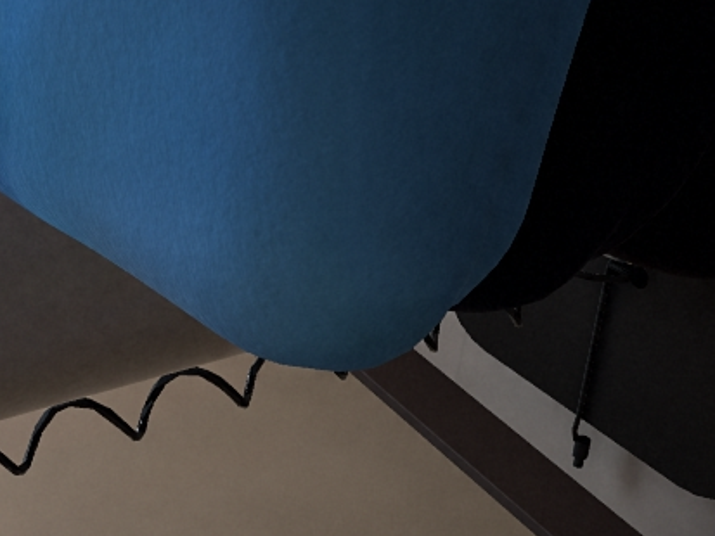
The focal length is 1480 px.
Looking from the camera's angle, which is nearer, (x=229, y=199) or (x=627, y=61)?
(x=229, y=199)

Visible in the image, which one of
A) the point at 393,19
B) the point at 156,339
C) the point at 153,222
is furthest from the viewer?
the point at 156,339

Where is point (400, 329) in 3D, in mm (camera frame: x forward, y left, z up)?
(165, -5, -7)

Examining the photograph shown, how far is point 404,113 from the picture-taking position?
149 millimetres

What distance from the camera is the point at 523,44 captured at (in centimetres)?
15.0

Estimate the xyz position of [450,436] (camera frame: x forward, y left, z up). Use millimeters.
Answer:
(1318, -83, -150)

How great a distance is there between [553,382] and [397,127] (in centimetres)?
107.9

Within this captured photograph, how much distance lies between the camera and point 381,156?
0.496ft

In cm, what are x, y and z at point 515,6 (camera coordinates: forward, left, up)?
(14.7, -1.5, 2.6)

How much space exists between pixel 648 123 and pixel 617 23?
14 mm

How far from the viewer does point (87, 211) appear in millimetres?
186

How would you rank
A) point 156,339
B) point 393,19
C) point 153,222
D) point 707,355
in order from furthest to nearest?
point 707,355 → point 156,339 → point 153,222 → point 393,19

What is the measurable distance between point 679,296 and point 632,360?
7.5 centimetres

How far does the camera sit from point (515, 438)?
1.33m

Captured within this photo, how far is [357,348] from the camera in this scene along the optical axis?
168 millimetres

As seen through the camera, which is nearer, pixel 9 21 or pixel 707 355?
pixel 9 21

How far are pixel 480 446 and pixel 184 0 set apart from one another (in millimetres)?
1177

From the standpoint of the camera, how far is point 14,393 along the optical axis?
0.75 meters

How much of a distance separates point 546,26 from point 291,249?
0.04 metres

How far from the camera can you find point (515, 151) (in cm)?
16.2

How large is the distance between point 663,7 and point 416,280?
5.3 cm

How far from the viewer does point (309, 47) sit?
0.15 meters
